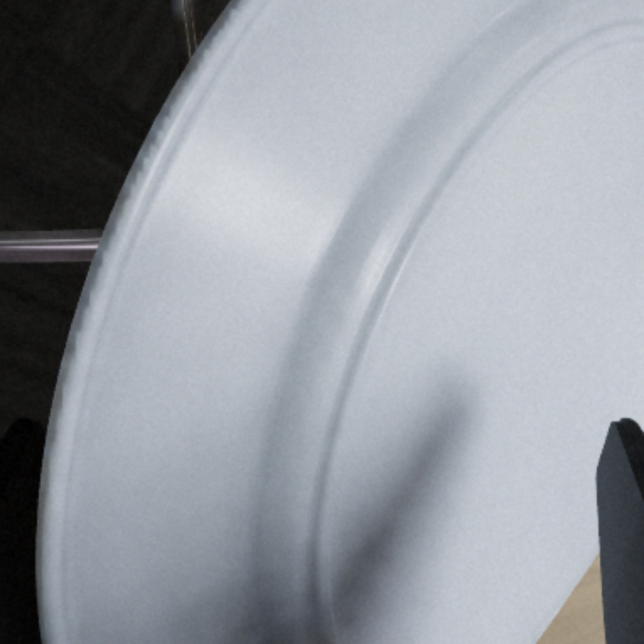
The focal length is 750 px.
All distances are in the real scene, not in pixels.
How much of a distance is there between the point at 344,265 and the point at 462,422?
38 mm

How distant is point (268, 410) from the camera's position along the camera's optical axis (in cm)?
8.9

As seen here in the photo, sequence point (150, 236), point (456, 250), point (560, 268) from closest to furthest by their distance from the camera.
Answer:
point (150, 236)
point (456, 250)
point (560, 268)

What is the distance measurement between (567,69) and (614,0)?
1.6 centimetres

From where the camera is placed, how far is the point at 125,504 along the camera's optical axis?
0.084 meters

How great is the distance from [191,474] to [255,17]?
0.050 meters

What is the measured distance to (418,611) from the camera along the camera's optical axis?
0.123 m

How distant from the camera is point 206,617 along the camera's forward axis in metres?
0.096

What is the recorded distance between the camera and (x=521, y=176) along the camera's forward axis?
10.1 cm

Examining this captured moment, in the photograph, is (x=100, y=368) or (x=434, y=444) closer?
(x=100, y=368)

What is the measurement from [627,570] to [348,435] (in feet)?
0.123

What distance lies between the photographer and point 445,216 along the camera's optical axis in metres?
0.092

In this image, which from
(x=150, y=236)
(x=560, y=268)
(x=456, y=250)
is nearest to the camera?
(x=150, y=236)

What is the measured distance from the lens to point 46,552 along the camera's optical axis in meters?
0.079

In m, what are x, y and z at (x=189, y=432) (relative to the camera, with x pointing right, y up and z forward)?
(-0.015, -0.012, 0.085)

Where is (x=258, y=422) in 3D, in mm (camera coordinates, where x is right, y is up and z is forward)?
(-7, -12, 89)

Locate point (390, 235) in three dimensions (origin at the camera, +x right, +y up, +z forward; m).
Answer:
(0.008, 0.010, 0.087)

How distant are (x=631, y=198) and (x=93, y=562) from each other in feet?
0.336

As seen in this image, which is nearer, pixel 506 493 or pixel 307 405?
pixel 307 405

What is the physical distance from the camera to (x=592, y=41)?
0.101 meters

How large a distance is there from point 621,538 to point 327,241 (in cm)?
5.2

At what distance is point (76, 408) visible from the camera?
0.246ft

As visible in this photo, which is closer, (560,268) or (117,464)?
(117,464)
